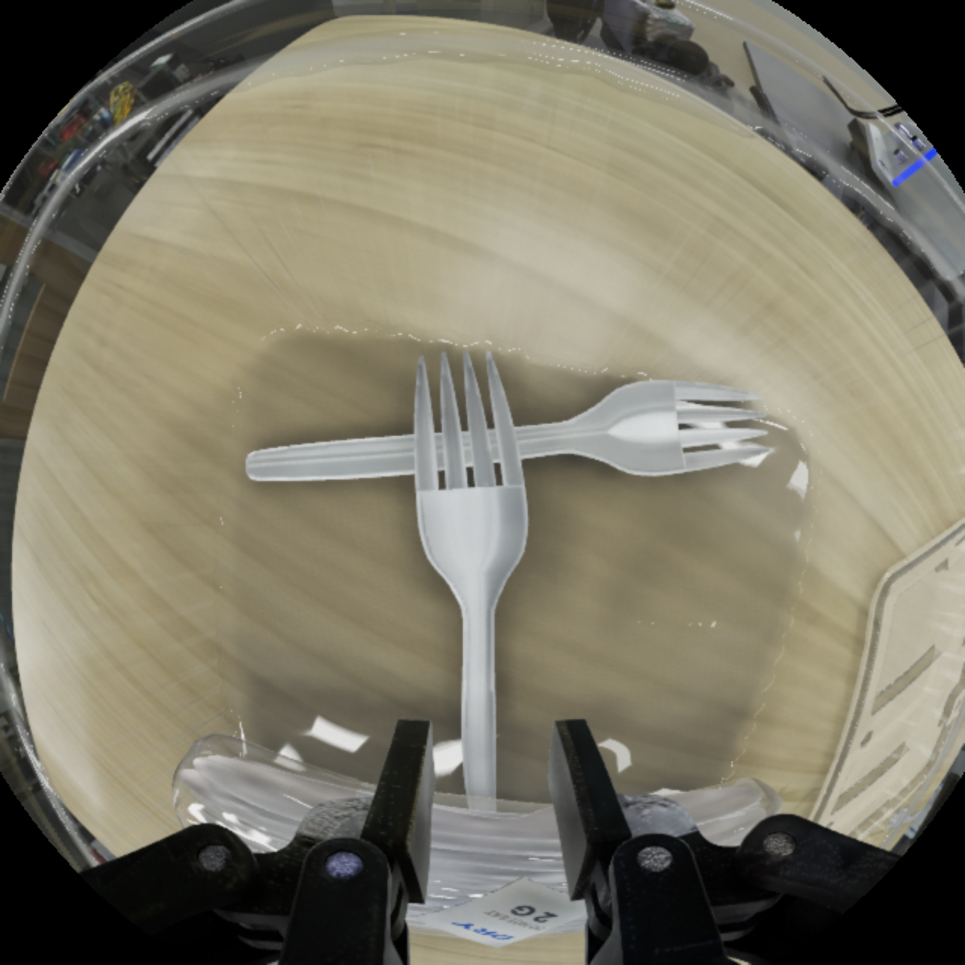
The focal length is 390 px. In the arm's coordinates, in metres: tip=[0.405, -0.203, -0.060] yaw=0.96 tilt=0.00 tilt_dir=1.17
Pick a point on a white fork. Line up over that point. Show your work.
White fork: at (483, 536)
Where the gripper would land: (491, 706)
Offset right in the picture ≈ -0.003 m
Offset up in the picture ≈ 0.049 m
Picture right, in the arm's axes = (cos(yaw), sin(yaw)) = (cos(0.96), sin(0.96)) = (0.574, 0.819)
Picture up, in the arm's axes = (-sin(yaw), cos(yaw)) = (-0.819, 0.574)
Move = offset right × picture right + offset up × picture up = -0.003 × (0.574, 0.819) + 0.049 × (-0.819, 0.574) = (-0.042, 0.026) m
New position = tip + move = (0.405, -0.203) + (-0.042, 0.026) = (0.363, -0.177) m
Distance to move = √((-0.042)² + 0.026²) = 0.049 m
Lined up before moving (within 0.02 m)? 0.049 ≥ 0.02, so no
